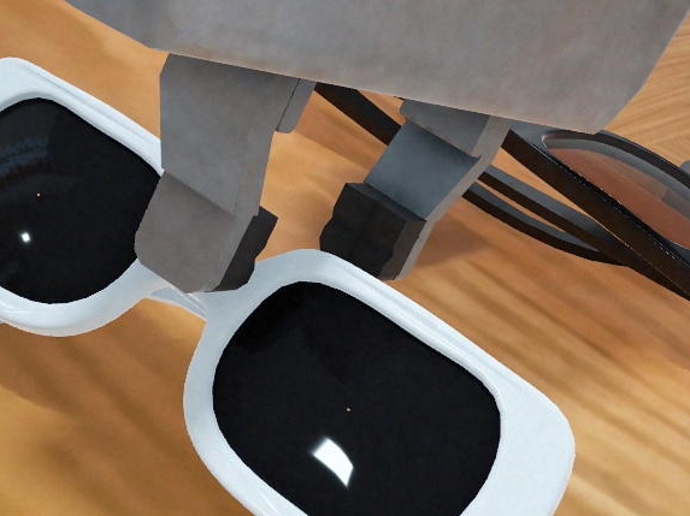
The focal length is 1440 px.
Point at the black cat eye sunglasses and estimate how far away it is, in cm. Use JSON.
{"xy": [658, 224], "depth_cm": 37.9}
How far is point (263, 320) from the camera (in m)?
0.272
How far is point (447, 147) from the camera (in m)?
0.329
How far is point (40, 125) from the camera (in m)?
0.301
